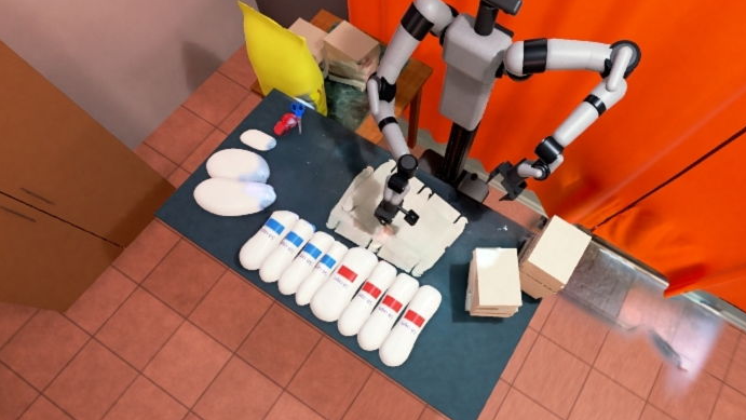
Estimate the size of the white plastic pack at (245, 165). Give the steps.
Real size ≈ 23.1 cm
Opposite edges: (207, 162), (268, 167)
Size in the image = √((268 - 207)² + (167 - 162)²) = 61 px
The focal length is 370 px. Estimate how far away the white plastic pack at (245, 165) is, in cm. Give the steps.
Depth = focal length · real size / size in the image = 370 · 23.1 / 61 = 140.1 cm
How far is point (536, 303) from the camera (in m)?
1.41
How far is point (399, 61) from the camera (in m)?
1.17
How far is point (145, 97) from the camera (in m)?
2.29
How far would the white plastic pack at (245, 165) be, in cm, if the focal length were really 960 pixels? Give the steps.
Depth = focal length · real size / size in the image = 960 · 23.1 / 61 = 363.5 cm
